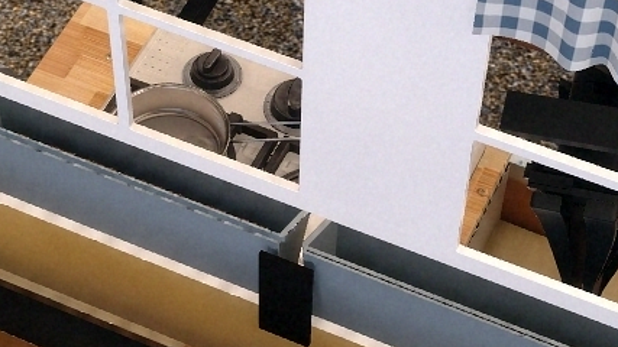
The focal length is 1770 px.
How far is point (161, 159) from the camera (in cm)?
121.5
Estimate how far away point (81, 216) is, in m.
1.24
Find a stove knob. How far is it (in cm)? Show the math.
Position in the image: (206, 77)
Edge pixels: (192, 81), (230, 62)
Span in pixels = √((230 - 192)² + (81 - 62)²) = 42 px
Real span ≈ 3.4 cm
Distance from the camera = focal length × real span / span in pixels = 1770 × 3.4 / 42 = 143.3 cm
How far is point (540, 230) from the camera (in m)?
1.46
